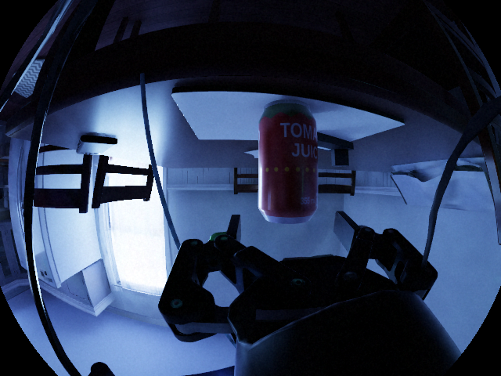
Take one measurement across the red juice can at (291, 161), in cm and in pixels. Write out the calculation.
Actual span ≈ 6.1 cm
Opposite edges: (258, 161), (317, 161)
Span in the image = 317 − 258 = 59 px
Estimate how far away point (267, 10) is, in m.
0.61
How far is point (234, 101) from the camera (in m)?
0.18
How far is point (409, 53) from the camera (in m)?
0.31
